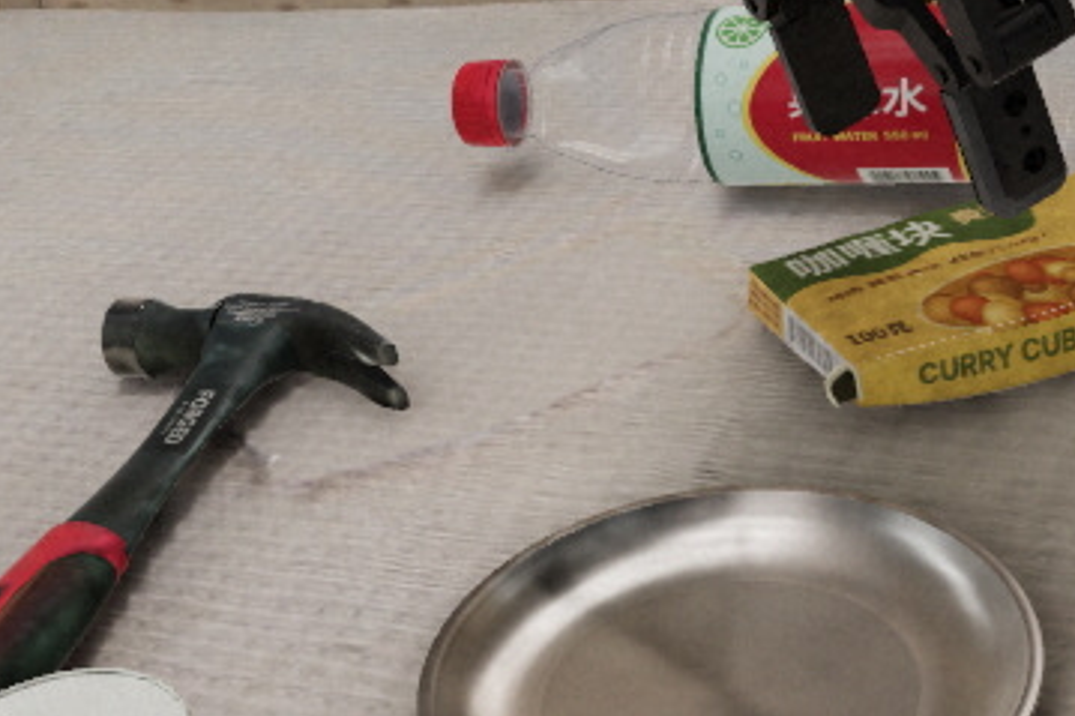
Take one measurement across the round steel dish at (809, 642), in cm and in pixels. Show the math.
Physical size ≈ 13.7 cm
Opposite edges: (419, 683), (1041, 683)
Apparent size = 1041 − 419 = 622 px
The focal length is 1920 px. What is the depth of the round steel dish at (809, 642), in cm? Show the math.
Depth = focal length × physical size / apparent size = 1920 × 13.7 / 622 = 42.3 cm
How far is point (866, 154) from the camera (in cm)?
63.9
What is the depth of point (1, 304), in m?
0.71
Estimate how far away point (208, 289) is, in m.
0.69
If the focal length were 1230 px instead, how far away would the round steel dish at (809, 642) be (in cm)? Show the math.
Depth = focal length × physical size / apparent size = 1230 × 13.7 / 622 = 27.1 cm
